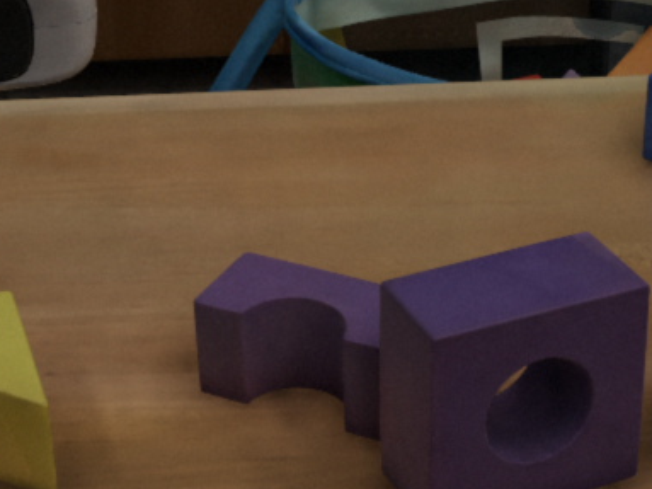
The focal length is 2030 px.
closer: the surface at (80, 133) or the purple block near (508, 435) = the purple block near (508, 435)
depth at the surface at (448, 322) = 0.61 m
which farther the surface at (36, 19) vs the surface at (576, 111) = the surface at (576, 111)
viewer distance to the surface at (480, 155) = 0.87 m
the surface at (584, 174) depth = 0.85 m
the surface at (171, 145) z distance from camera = 0.88 m
